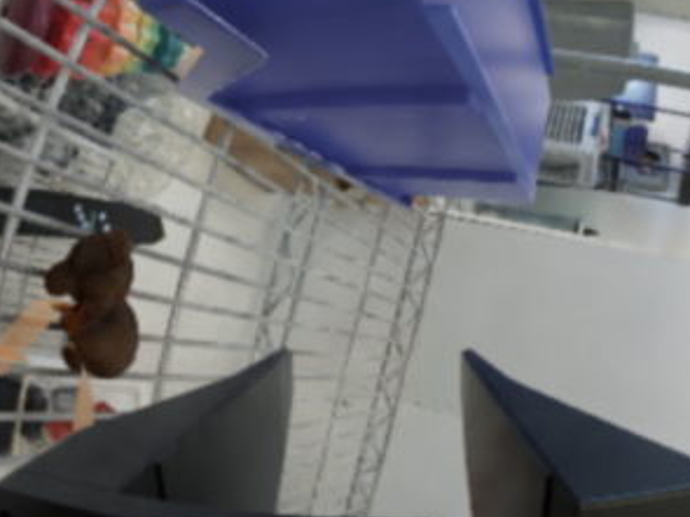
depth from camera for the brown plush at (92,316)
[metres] I'd say 0.165 m.
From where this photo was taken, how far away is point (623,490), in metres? Approximately 0.048 m.
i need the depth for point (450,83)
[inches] Maybe 7.4 in.
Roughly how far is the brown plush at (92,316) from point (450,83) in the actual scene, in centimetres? Straight line: 16.0 cm.
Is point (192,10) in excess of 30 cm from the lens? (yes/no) no
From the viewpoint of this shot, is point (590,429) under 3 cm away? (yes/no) no
